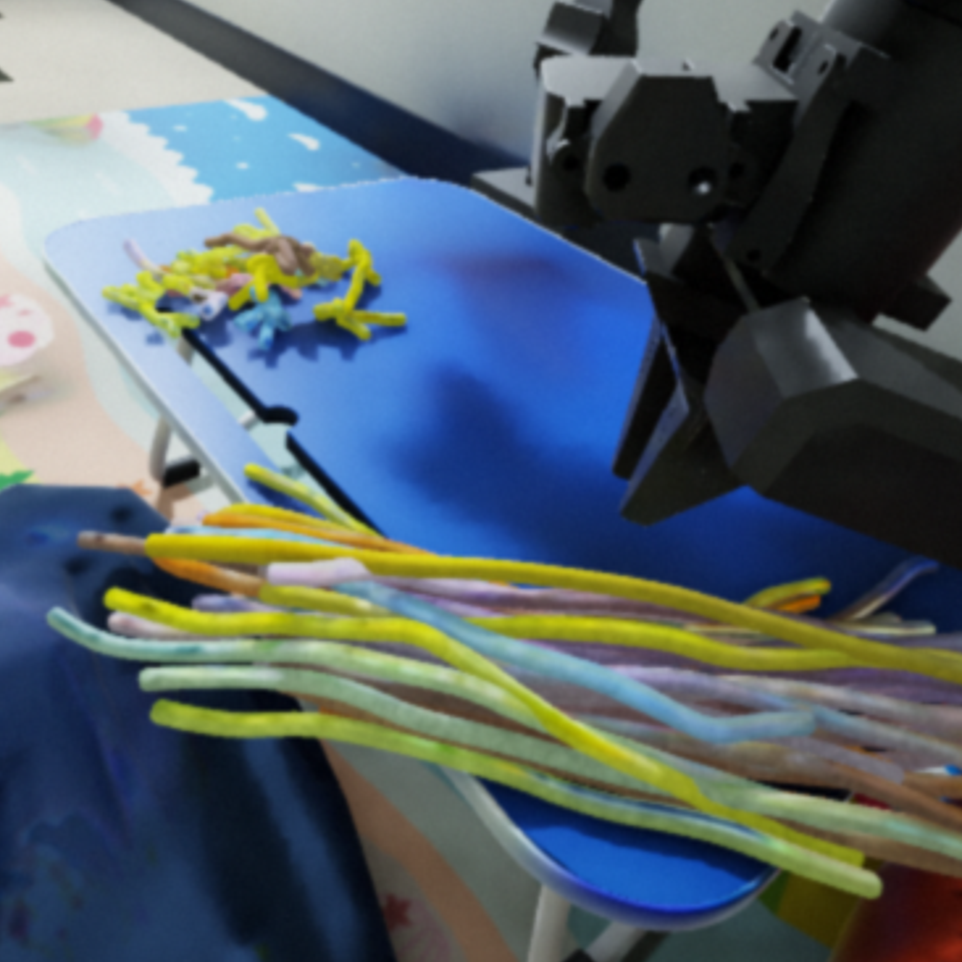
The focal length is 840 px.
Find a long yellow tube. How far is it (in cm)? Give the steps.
Pixel: (571, 632)
Edge pixels: (485, 617), (854, 667)
Span in the image = √((854 - 485)² + (667 - 617)²) = 372 px
True span ≈ 13.8 cm
Distance from the camera = focal length × true span / span in the image = 840 × 13.8 / 372 = 31.2 cm
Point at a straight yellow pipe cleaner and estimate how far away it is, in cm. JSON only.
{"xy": [555, 579], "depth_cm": 30.4}
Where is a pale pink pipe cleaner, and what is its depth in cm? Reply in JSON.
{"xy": [329, 571], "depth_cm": 29.4}
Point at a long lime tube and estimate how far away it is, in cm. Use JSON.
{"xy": [776, 852], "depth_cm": 27.2}
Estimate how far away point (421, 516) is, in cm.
40.3
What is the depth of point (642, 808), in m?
0.281
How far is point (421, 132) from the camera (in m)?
1.398
